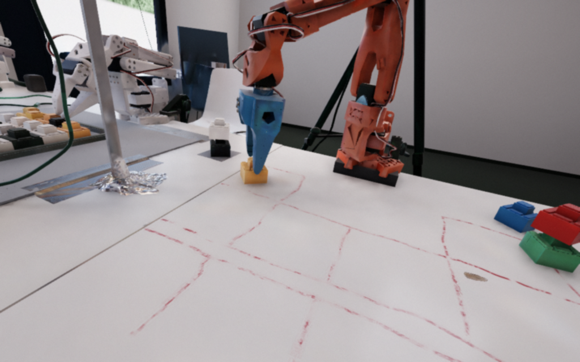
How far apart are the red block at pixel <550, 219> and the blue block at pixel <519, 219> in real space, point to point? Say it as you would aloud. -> Sixty-seven millimetres
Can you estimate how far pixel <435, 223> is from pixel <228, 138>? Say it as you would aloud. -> Three hundred twenty-two millimetres
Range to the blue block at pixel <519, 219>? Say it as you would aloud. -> Three hundred eight millimetres
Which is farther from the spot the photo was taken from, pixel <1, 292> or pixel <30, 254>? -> Pixel <30, 254>
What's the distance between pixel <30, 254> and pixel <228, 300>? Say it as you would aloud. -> One hundred fifty-nine millimetres
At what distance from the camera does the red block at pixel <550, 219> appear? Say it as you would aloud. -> Two hundred forty-six millimetres
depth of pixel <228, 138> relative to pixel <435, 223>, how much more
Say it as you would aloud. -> One hundred eight millimetres
